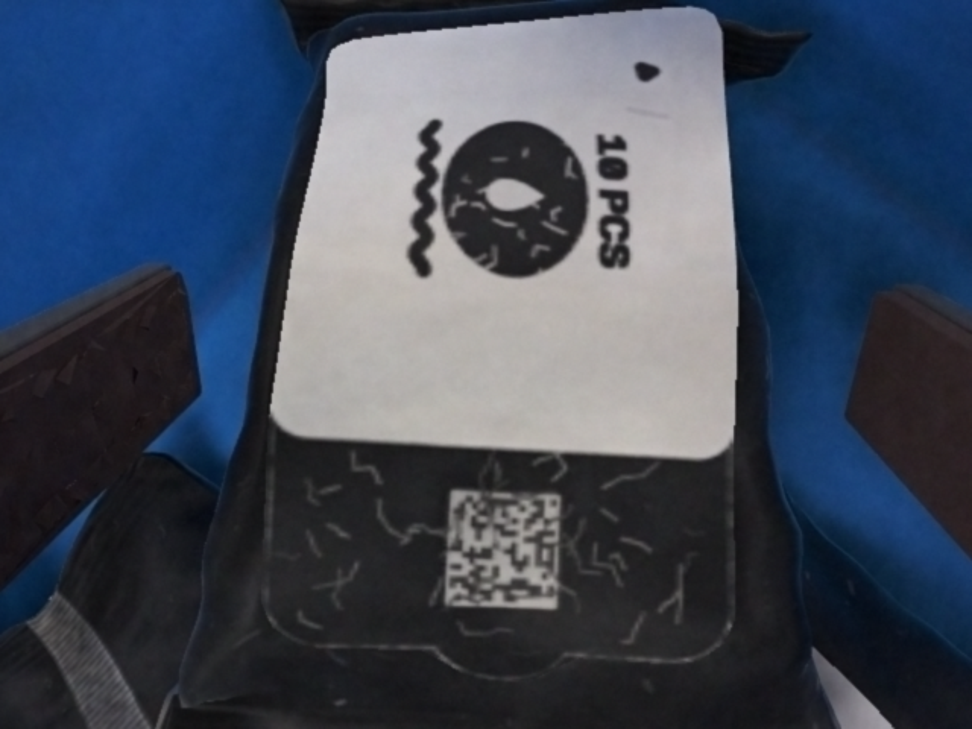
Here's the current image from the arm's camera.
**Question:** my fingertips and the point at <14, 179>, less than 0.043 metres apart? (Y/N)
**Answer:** N

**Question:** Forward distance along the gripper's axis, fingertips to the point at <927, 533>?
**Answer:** 0.012 metres.

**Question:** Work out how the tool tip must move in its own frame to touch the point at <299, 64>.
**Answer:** 0.045 metres left, 0.037 metres up and 0.052 metres forward in the gripper frame.

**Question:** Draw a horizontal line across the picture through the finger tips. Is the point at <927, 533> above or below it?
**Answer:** In the picture, the point at <927, 533> is below the finger tips.

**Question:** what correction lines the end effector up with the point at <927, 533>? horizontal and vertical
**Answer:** Just 0.072 metres right and 0.039 metres down.

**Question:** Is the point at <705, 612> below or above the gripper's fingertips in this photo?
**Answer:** The point at <705, 612> appears below the gripper's fingertips in the photo.

